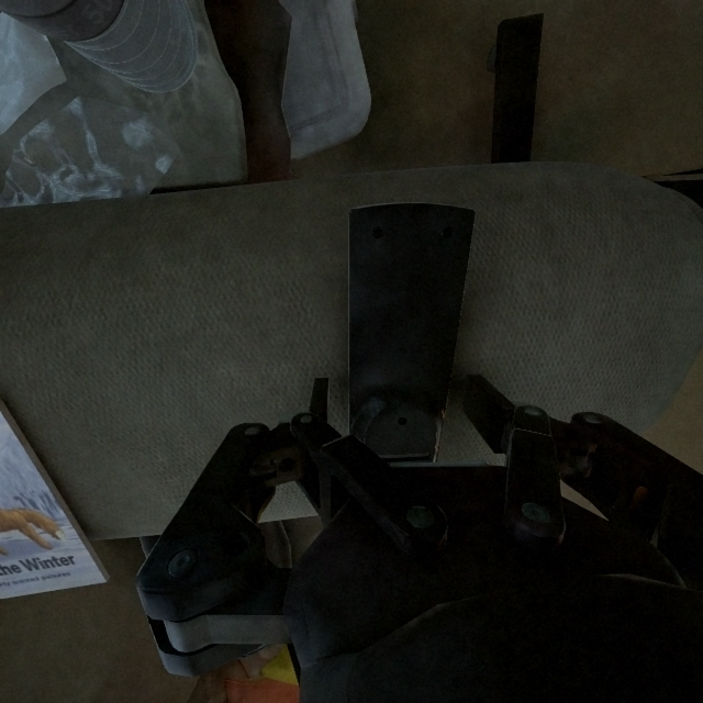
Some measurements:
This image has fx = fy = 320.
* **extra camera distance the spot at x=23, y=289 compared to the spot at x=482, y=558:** 3.3 inches
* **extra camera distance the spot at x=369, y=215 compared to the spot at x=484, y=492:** 1.4 inches
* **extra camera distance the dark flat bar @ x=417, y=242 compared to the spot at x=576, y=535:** 2.1 inches
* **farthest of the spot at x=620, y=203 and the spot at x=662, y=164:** the spot at x=662, y=164
